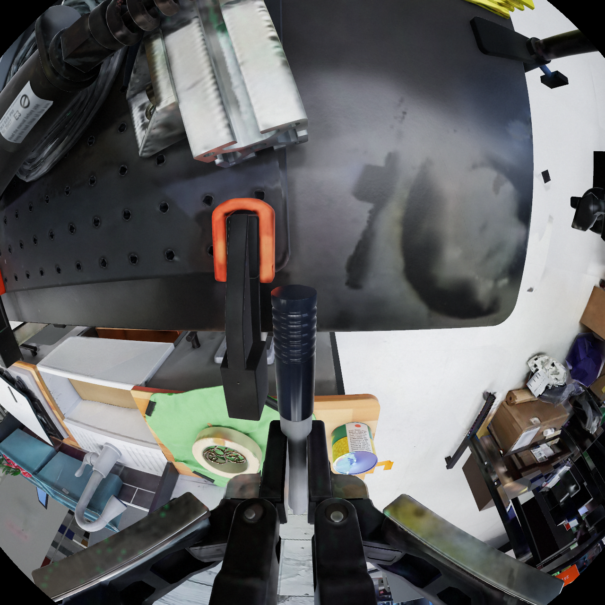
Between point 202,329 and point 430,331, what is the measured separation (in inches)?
38.30

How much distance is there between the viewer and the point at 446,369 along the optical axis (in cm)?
102.1

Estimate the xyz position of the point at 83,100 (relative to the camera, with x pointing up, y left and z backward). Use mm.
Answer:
(115, 125, -84)

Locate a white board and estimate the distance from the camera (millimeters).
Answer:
(25, 409), 377 millimeters

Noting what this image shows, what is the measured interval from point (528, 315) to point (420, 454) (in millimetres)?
957

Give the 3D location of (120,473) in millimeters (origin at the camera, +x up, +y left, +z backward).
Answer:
(-414, 439, -448)

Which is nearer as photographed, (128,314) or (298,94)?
(298,94)

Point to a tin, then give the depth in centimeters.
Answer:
(350, 443), 32.7 centimeters

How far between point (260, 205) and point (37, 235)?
17.6 cm

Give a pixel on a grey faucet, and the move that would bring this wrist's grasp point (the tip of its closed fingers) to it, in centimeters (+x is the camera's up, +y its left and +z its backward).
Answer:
[116,506], offset (-31.9, 33.9, -20.1)

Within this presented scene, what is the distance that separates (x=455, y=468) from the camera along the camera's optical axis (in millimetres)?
1361

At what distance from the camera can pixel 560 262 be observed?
0.806 metres

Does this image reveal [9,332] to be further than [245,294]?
Yes

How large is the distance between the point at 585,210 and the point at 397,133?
0.110m

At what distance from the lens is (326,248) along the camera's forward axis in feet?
0.451

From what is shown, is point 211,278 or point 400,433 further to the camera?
point 400,433

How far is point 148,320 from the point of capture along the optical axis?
0.516ft

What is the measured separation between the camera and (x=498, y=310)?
14.8cm

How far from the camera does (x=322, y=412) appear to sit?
14.04 inches

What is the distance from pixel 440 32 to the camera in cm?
8.3
